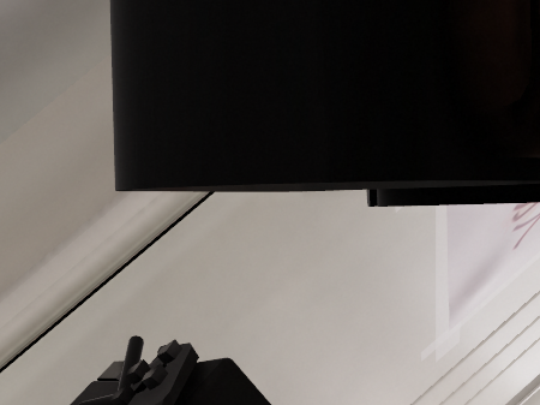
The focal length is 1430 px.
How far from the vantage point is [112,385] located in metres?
0.278

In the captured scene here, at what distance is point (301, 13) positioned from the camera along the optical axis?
0.139 ft

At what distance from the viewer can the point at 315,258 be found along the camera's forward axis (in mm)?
687

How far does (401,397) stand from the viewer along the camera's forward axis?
104.4cm

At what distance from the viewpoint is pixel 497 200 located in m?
0.067

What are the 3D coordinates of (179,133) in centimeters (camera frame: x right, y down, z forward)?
(-0.3, -0.2, 4.3)

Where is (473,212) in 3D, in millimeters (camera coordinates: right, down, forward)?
(115, 5, 818)

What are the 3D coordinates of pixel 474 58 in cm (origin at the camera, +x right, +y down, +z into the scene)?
(0.6, -0.5, 4.6)

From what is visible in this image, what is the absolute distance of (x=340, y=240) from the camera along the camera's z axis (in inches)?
27.31

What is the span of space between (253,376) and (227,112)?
72.1 centimetres

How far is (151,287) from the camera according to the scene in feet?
1.882

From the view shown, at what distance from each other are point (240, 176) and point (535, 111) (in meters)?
0.010

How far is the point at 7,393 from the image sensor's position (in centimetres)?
55.0

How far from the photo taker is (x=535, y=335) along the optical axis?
1235mm
